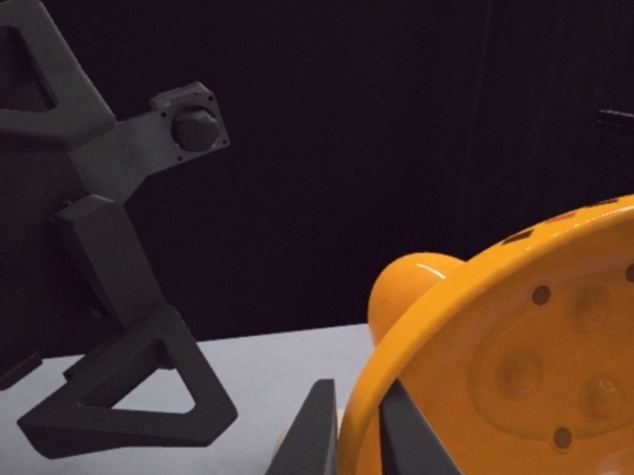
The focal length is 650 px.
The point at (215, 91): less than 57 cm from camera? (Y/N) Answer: N.
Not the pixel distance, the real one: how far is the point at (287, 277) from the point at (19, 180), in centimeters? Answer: It's about 124 cm.
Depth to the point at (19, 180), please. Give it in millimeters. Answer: Roughly 239 mm.
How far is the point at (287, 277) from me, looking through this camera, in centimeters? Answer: Close to 147 cm.
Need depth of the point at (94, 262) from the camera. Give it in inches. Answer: 10 in.
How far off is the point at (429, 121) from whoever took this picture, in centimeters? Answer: It's about 152 cm away.
